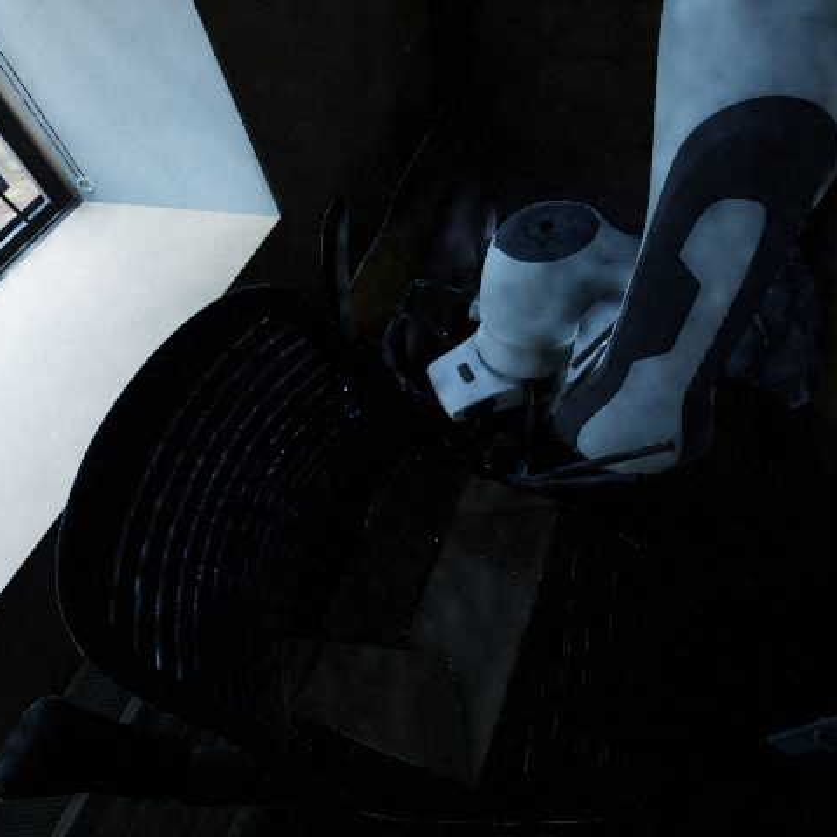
Would you mind estimating how wide the cardboard box located at column 494, row 560 is? Use meters. Tell me briefly.
0.255 meters
I'm trying to figure out if the black office chair located at column 300, row 562 or the cardboard box located at column 494, row 560 is closer to the camera. Which? Tell me briefly.
Closer: the cardboard box
